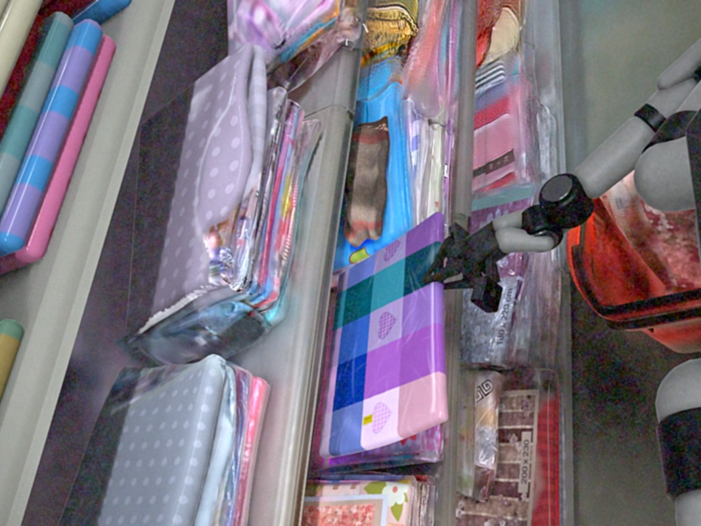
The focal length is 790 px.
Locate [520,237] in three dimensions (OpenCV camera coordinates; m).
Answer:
(0.250, -0.037, 1.158)

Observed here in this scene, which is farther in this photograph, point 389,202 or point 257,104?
point 389,202

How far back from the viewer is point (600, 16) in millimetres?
2194

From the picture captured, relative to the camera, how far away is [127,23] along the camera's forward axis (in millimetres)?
1051

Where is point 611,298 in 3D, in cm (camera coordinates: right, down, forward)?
(49.8, 6.8, 150.2)

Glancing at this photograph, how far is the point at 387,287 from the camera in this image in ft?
4.334

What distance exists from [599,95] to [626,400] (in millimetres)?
844

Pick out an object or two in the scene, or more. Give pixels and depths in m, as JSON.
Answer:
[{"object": "packets", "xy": [135, 440], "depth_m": 1.068}, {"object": "grey cloth", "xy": [371, 166], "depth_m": 1.502}]

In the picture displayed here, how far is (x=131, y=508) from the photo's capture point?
1003 millimetres

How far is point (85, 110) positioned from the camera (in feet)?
3.182

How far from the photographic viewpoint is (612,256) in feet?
5.254

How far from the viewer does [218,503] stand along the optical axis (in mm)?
1014

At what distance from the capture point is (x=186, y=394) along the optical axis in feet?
3.458

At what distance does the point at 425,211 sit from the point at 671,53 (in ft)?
2.994

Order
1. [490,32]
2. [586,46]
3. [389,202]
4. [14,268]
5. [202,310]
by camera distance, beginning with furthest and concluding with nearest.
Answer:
[586,46], [490,32], [389,202], [202,310], [14,268]

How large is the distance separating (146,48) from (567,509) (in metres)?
1.119

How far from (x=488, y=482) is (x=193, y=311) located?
2.229 feet

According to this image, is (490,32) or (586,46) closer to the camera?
(490,32)
